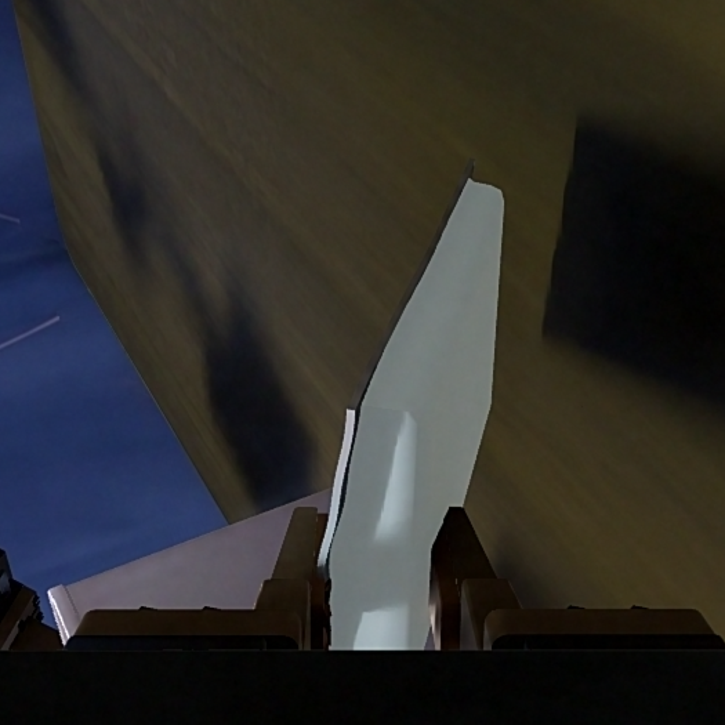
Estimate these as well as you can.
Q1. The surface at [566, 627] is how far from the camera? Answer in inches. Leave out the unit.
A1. 4.5

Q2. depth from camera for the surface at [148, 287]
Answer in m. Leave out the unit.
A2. 0.640

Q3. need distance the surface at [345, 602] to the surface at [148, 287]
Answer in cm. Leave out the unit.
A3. 50.5

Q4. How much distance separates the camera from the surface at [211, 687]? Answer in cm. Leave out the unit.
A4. 9.7

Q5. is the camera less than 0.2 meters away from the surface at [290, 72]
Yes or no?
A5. No

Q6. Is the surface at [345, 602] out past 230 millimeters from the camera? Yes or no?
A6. No

